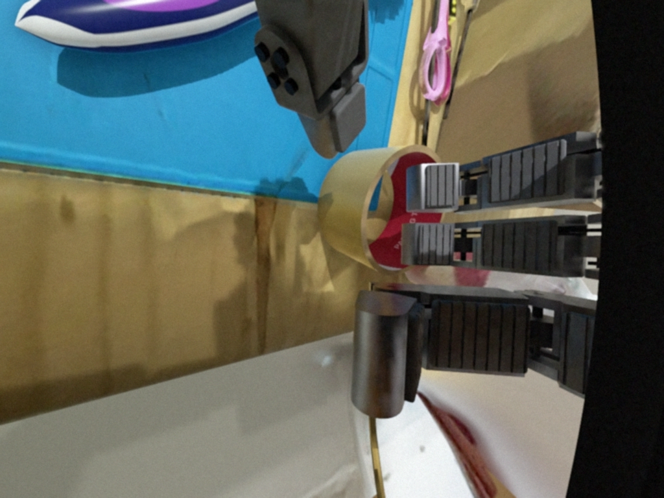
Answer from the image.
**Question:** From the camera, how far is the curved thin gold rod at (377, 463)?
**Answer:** 20.9 cm

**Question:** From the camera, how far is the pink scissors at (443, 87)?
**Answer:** 17.4 cm

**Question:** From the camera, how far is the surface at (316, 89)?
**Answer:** 6.5 cm

